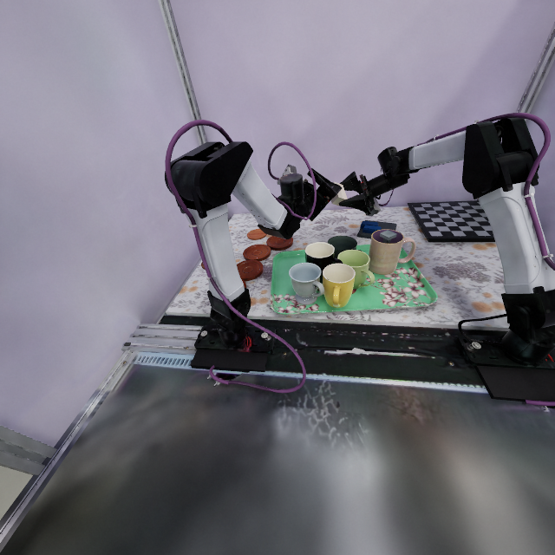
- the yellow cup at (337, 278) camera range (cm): 64.8
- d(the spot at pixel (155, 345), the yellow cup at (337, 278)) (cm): 52.8
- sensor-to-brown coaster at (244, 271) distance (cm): 81.2
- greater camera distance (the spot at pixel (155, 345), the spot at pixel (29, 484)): spot at pixel (155, 345)
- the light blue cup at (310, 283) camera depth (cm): 59.3
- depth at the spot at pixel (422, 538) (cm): 30.6
